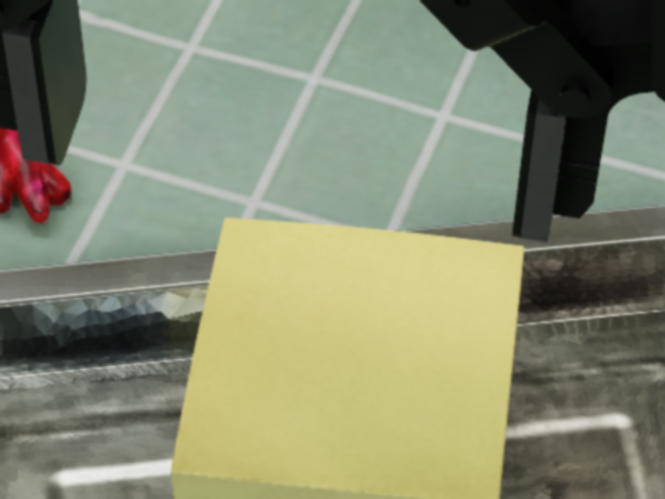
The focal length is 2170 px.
Give me the range from the camera to the spot at (x=24, y=465).
A: 54.4 centimeters B: 13.2 centimeters C: 6.5 centimeters D: 26.8 centimeters
A
Give me the depth of the spot at (x=3, y=427).
A: 115.0 centimeters B: 501.0 centimeters C: 55.1 centimeters D: 240.1 centimeters
C
I need the actual distance from the spot at (x=428, y=308) to the spot at (x=521, y=362), not the on-screen one.
A: 8.2 centimeters B: 12.9 centimeters C: 32.2 centimeters D: 20.4 centimeters
A
From where this photo was taken, how far away is the spot at (x=81, y=463)?
A: 276.6 centimeters B: 54.4 centimeters C: 93.5 centimeters D: 160.8 centimeters
B
What's the depth of the spot at (x=428, y=308) in this frame?
A: 23.2 centimeters B: 33.6 centimeters C: 48.7 centimeters
C
Guess how far the spot at (x=521, y=362) is from the lens.
A: 25.8 centimeters B: 56.2 centimeters C: 122.7 centimeters D: 11.8 centimeters
B
Please tell me whether the spot at (x=399, y=308) or the spot at (x=6, y=75) is farther from the camera.
A: the spot at (x=399, y=308) B: the spot at (x=6, y=75)
A
